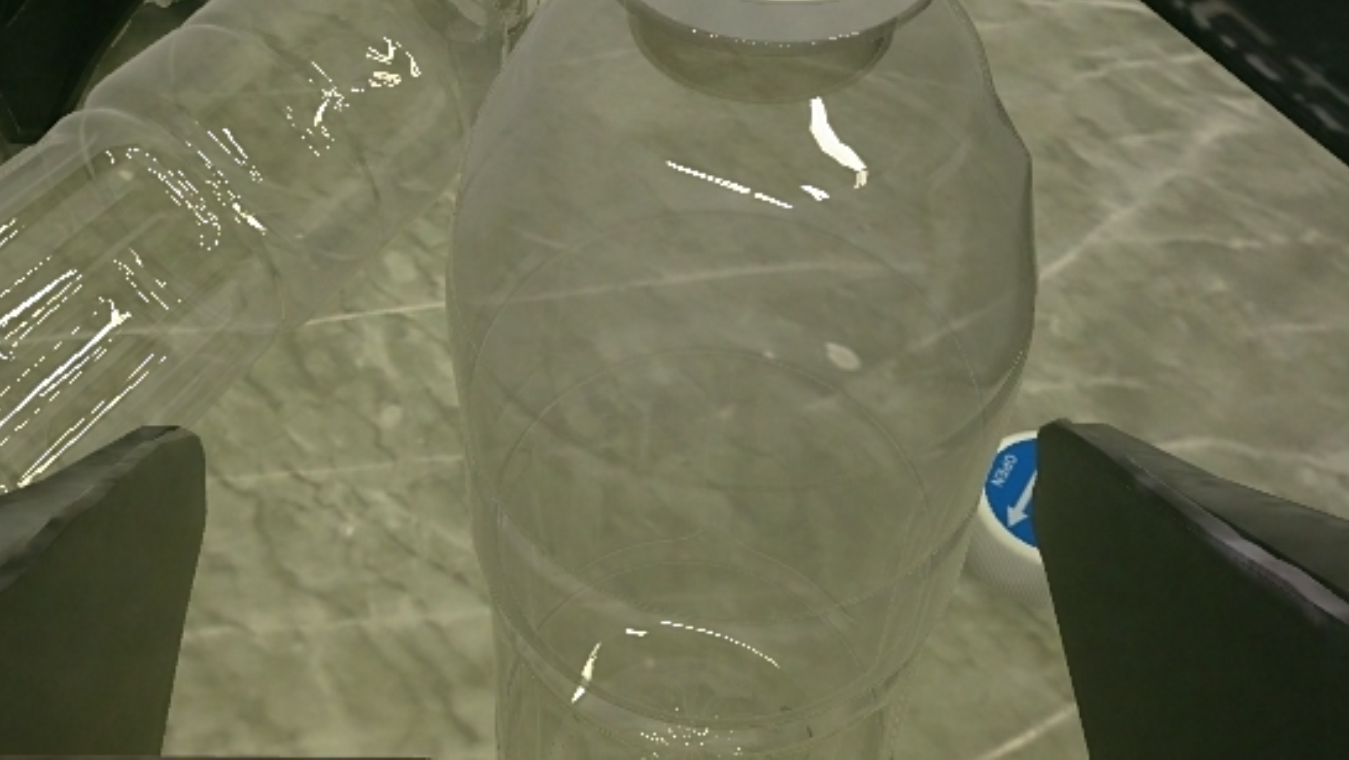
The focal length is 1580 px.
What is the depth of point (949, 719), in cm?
27.7
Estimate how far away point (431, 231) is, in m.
0.360
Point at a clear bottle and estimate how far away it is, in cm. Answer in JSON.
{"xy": [672, 261], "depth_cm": 13.9}
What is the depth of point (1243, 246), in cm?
35.0
